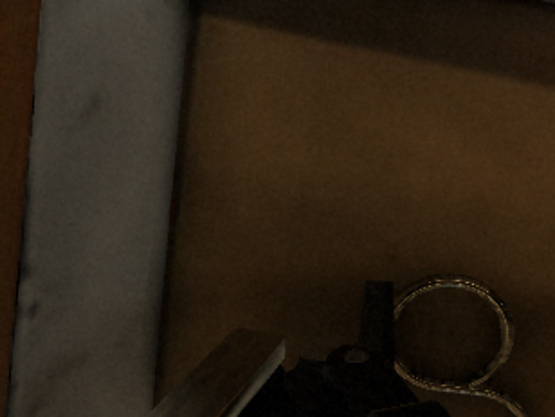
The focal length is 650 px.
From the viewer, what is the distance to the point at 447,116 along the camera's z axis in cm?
15.5

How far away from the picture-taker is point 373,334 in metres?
0.132

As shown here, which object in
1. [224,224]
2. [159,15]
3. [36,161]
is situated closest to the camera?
[36,161]

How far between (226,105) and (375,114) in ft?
0.123

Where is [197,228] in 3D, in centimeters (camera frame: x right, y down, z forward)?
(-2.1, 0.5, 17.6)

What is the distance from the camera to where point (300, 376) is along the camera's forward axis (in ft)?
0.403

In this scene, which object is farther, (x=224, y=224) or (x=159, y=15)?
(x=224, y=224)

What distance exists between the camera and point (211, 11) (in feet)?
0.515

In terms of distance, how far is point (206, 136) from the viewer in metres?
0.167

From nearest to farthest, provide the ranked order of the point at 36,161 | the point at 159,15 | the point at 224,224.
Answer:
the point at 36,161 → the point at 159,15 → the point at 224,224

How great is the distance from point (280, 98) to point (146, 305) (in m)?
0.063

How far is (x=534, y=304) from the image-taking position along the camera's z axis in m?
0.168

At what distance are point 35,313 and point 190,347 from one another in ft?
0.268

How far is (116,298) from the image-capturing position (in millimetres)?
148

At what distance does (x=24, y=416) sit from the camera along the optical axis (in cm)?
11.5

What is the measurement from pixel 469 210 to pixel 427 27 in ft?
0.154

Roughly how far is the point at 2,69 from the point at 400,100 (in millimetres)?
95

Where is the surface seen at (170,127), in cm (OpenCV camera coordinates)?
(-2.6, -2.0, 16.1)

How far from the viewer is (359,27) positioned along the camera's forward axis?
15.2 centimetres

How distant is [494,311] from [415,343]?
0.078 ft

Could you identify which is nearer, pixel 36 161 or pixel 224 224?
pixel 36 161

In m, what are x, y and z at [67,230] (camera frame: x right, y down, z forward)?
(-0.036, 0.004, 0.117)
